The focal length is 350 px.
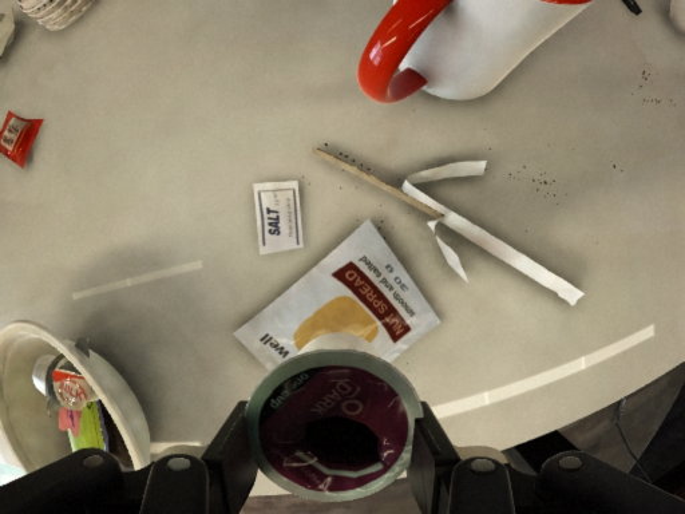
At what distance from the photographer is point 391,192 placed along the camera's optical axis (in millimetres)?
183

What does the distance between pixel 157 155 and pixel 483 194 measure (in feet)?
0.663

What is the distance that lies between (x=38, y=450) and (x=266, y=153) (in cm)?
28.5

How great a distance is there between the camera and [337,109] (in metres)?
0.190

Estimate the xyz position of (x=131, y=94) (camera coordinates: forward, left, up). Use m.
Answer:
(0.194, 0.148, 0.114)

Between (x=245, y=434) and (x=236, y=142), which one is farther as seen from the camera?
(x=236, y=142)

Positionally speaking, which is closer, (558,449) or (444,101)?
(444,101)

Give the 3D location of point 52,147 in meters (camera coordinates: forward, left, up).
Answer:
(0.198, 0.229, 0.086)

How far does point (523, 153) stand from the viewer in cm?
18.6

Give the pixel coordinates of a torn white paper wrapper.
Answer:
(502,252)

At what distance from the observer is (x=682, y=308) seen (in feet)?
0.595

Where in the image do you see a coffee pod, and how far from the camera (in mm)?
(311, 416), 88 mm

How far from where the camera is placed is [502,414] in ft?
0.617

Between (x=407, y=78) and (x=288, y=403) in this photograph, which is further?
(x=407, y=78)

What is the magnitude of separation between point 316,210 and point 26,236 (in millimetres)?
243

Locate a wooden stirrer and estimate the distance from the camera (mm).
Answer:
[332, 159], 185 mm

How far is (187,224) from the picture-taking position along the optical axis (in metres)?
0.194

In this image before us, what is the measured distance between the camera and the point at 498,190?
0.613ft

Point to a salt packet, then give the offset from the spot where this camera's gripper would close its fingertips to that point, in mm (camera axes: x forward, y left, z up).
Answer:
[276,226], offset (86, 34, 72)

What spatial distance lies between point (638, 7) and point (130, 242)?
46.8 cm

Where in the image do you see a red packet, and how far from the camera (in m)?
[16,130], 0.193 m

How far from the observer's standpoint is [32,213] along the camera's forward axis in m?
0.199
